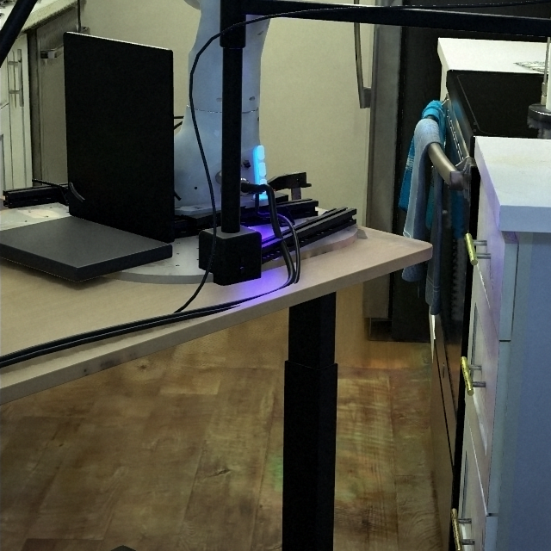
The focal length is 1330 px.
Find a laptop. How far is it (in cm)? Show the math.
Pixel: (115, 182)
Edges: (79, 281), (121, 40)
Apparent size = √((121 − 79)² + (281 − 40)²) = 245 px
Actual size ≈ 34.4 cm
Distance from the camera = focal length × actual size ÷ apparent size = 1330 × 34.4 ÷ 245 = 186.7 cm
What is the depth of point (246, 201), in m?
2.03
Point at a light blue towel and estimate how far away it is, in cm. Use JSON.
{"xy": [412, 225], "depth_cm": 277.6}
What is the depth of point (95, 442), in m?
3.18
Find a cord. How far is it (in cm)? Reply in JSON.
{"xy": [129, 330], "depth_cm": 157.0}
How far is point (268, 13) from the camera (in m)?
1.70
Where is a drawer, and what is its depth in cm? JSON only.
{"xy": [501, 263], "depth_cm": 197.8}
